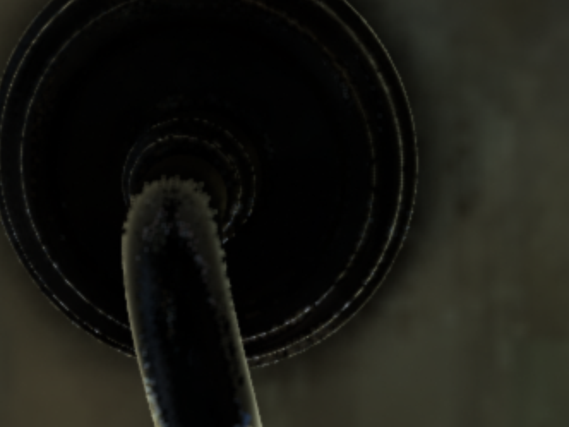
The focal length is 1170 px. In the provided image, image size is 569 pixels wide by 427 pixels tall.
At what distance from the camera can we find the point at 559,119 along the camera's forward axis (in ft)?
0.62

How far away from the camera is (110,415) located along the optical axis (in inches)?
7.95

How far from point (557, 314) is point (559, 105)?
3.5cm

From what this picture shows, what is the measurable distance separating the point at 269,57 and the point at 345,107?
0.01 metres

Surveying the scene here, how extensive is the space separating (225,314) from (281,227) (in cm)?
4.8

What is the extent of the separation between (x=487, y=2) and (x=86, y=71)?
0.06 metres

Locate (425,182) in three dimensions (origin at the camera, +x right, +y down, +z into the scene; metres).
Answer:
(0.023, -0.005, 0.192)

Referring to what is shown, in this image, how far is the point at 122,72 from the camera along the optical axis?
0.588 ft

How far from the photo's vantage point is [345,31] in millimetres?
178

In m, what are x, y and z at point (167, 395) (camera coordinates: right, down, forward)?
(-0.013, 0.021, 0.134)

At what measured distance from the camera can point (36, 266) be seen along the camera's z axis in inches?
7.36

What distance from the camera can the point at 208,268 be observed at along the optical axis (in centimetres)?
13.7

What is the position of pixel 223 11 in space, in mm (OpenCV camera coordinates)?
(-9, -29, 175)

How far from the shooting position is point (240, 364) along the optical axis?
13.7cm

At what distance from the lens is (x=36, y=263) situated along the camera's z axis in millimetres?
187

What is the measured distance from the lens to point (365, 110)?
179mm
